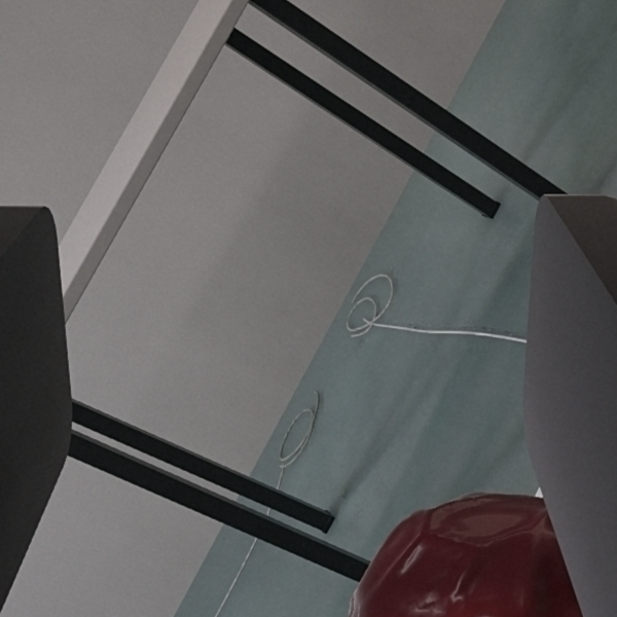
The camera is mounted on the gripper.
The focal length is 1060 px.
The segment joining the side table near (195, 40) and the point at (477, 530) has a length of 156.5 centimeters.
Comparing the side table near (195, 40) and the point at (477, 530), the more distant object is the side table near (195, 40).
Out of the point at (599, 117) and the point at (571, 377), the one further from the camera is the point at (599, 117).
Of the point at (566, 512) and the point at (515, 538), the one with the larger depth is the point at (515, 538).
